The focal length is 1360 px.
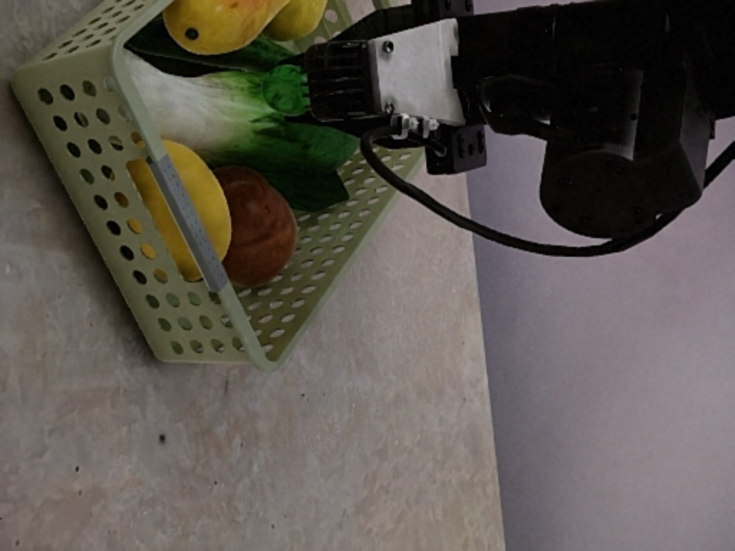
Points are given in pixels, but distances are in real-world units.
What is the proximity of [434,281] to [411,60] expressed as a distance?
0.494 m

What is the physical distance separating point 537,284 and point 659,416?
0.159 meters

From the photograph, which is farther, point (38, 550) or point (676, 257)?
point (676, 257)

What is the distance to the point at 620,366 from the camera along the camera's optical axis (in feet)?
3.909

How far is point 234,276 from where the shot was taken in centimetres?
82.1

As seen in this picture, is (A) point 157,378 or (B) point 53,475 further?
(A) point 157,378

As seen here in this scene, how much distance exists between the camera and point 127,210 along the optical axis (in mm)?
738

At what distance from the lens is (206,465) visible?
838 millimetres

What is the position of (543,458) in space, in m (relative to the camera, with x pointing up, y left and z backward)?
(-0.166, -0.159, -1.233)

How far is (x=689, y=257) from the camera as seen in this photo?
1156 mm

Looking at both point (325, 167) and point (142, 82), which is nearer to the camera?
point (142, 82)

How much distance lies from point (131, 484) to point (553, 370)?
539 millimetres

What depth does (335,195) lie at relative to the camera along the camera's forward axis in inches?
35.64

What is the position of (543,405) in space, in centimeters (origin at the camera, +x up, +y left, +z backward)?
(-11.7, -15.9, -123.0)

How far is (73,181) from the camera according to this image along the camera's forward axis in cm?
74.4

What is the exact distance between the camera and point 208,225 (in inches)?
29.41

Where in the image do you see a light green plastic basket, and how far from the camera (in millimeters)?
(91,42), 709 millimeters

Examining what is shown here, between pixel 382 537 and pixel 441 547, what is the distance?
0.305ft
